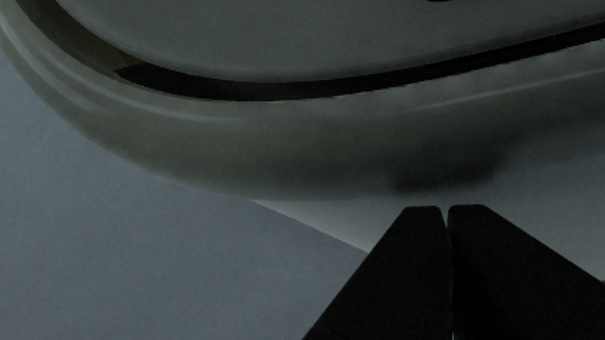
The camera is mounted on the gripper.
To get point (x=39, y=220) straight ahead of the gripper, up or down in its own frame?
Down.
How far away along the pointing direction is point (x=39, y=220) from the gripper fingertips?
Approximately 133 mm.
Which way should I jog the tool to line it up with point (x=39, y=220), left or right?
Left.
